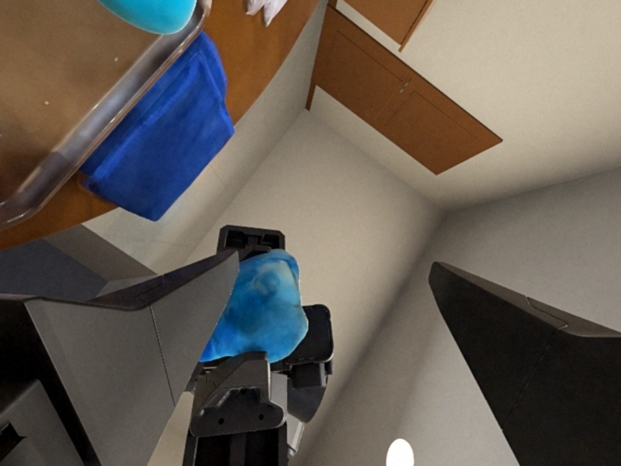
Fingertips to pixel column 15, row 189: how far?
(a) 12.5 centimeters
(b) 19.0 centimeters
b
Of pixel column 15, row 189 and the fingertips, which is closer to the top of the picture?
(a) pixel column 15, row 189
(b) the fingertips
a
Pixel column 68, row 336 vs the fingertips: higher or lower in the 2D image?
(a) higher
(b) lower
b
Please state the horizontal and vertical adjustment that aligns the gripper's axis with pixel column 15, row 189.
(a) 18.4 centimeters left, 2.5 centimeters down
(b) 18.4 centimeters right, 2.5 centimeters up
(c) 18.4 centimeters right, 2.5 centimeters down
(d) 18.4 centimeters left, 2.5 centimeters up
d
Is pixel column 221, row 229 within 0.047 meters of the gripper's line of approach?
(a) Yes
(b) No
b
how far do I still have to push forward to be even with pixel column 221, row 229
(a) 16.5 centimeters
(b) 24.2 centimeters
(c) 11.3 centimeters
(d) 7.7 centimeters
c
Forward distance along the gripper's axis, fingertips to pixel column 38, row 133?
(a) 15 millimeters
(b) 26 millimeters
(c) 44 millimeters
c
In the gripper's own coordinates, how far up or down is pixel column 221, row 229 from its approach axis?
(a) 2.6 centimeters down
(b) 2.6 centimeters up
a
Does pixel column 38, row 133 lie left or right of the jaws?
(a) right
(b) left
b
